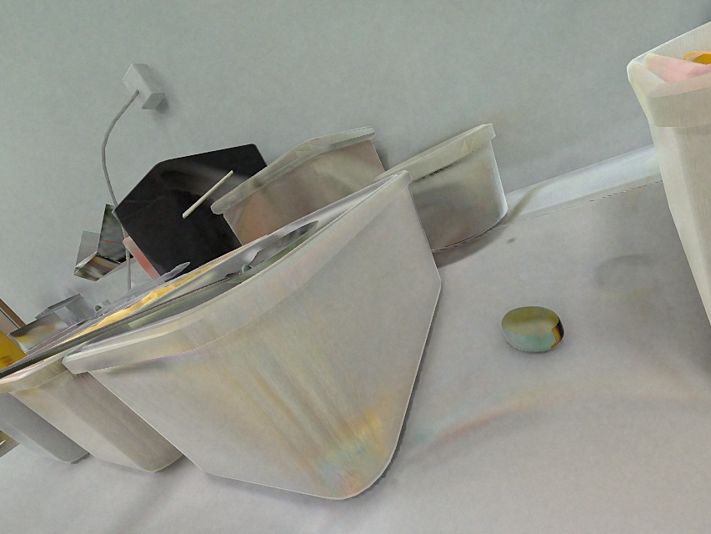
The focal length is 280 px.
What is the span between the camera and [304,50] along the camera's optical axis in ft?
1.424

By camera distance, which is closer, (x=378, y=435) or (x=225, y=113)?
(x=378, y=435)

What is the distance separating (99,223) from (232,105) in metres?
0.781

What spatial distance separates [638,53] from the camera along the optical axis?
0.928 ft

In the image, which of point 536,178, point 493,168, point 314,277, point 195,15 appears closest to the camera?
point 314,277

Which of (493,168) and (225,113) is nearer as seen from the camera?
(493,168)

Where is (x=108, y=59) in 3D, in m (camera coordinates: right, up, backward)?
(-0.508, 0.431, -0.620)

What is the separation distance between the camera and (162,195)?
1.339 ft

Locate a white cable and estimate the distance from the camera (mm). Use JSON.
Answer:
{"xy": [103, 148], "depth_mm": 544}

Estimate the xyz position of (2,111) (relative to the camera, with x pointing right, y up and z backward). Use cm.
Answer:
(-105.6, 46.8, -91.4)

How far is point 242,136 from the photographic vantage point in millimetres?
561

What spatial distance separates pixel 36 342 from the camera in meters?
1.244

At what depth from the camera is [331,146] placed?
0.313 metres

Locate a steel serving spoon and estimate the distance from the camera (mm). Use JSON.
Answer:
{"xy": [302, 232], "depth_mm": 272}

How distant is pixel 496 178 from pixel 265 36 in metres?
0.419

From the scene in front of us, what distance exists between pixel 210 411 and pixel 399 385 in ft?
0.273

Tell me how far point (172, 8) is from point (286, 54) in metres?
0.233

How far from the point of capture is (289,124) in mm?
504

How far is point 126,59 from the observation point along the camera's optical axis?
599 millimetres
